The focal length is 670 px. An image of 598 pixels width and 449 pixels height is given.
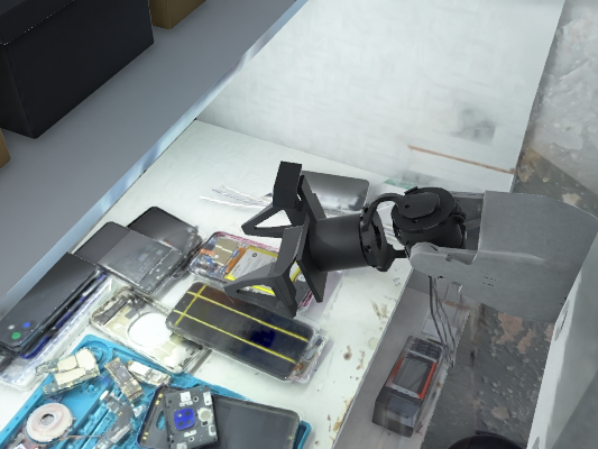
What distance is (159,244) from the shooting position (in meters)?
0.917

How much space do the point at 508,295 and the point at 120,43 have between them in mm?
463

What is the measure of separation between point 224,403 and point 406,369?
36.5 centimetres

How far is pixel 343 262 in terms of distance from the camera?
0.689m

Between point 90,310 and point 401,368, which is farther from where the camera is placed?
point 401,368

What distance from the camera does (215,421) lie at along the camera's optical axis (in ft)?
2.482

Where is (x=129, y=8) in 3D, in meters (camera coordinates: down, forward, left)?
(-0.221, 0.684, 0.173)

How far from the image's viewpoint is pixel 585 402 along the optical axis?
0.318 m

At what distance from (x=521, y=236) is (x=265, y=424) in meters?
0.349

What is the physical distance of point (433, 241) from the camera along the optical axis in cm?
64.8

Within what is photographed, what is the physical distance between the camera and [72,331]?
0.837 m

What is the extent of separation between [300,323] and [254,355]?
72mm

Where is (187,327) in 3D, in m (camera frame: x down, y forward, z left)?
(0.126, 0.823, 0.137)

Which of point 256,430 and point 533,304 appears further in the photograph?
point 256,430

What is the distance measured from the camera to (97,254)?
0.904m

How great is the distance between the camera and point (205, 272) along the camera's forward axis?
0.897 m

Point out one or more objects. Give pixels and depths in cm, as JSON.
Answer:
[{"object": "dark grey handheld electronics", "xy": [413, 370], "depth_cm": 103.5}, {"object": "small phone component", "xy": [147, 373], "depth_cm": 79.1}, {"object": "circuit board", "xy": [74, 373], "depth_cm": 78.4}, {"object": "black phone", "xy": [255, 324], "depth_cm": 83.1}]

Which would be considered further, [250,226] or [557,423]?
[250,226]
